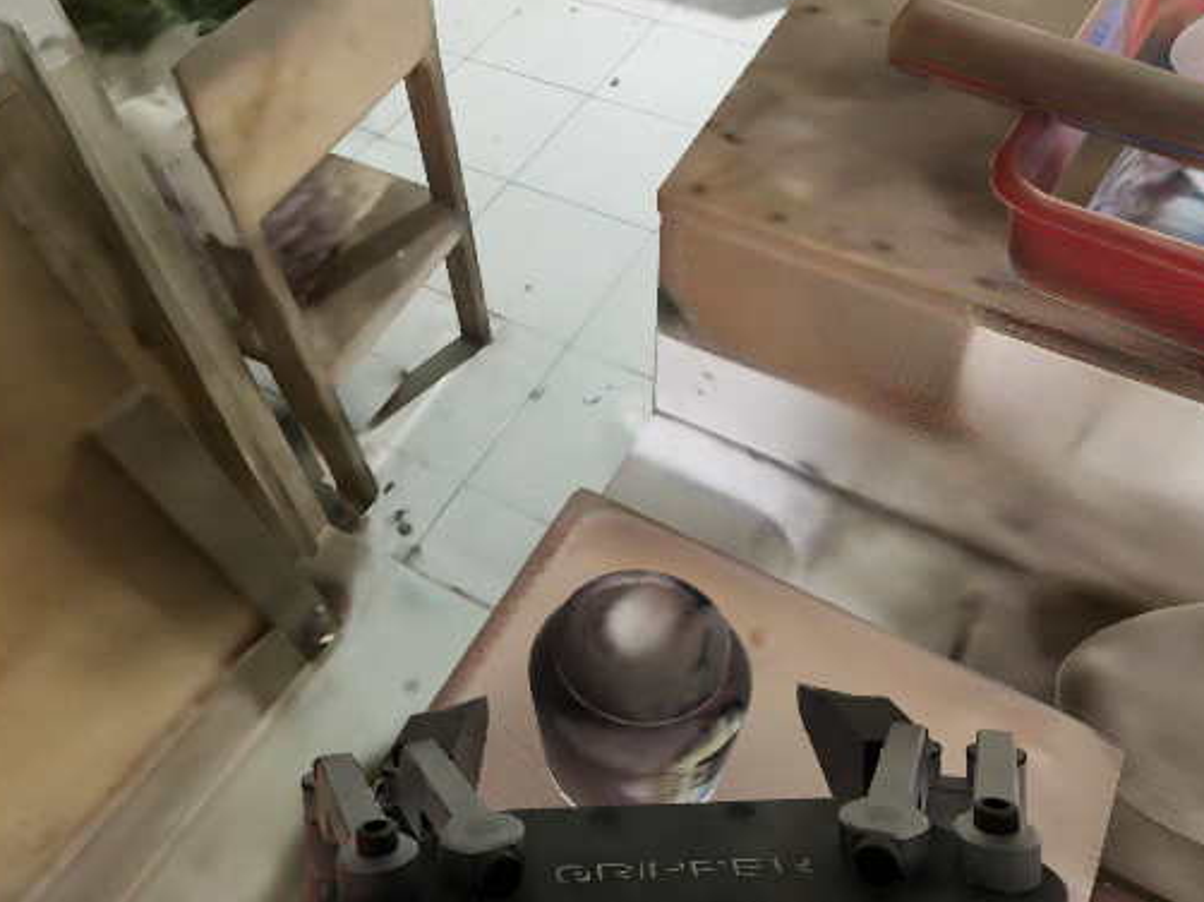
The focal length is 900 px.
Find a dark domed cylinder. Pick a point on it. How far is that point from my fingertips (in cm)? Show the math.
Where the fingertips would meet: pixel (639, 692), depth ~ 22.9 cm
Dark domed cylinder: pixel (634, 665), depth ~ 18.9 cm
Ahead = object depth - fingertip depth = 18.9 - 22.9 = -4.0 cm
Right of the fingertips ~ -0.4 cm
Down from the fingertips ~ -1.5 cm
Distance = sqrt(ahead**2 + right**2 + down**2) = sqrt((-4.0)**2 + (-0.4)**2 + (-1.5)**2) = 4.3 cm
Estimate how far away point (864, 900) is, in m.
0.108
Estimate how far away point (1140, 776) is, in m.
0.375
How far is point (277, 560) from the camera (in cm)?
125.8
